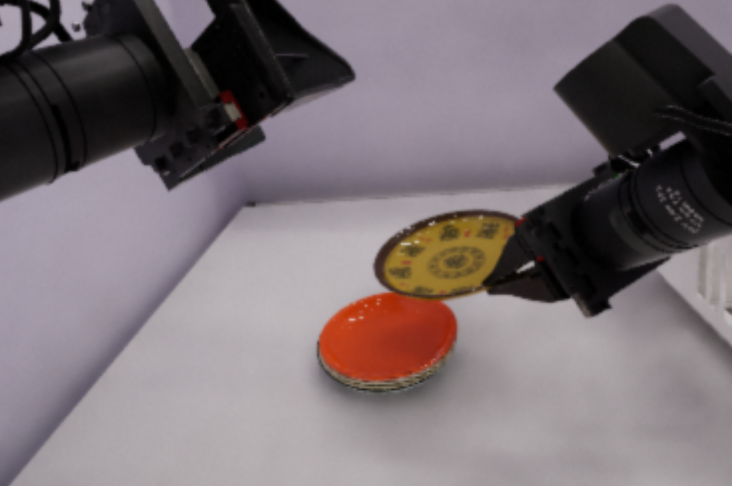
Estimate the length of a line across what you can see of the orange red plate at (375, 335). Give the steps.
Actual size ≈ 15.1 cm
Edges: (319, 336), (456, 336)
Apparent size = 456 - 319 = 137 px
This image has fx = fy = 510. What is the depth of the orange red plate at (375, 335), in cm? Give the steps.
Distance = focal length · actual size / apparent size = 510 · 15.1 / 137 = 56.2 cm
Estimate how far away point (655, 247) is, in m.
0.299
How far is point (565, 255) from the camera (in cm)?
34.7
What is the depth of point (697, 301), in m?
0.523
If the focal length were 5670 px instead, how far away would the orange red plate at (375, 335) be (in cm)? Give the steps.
Distance = focal length · actual size / apparent size = 5670 · 15.1 / 137 = 624.9 cm
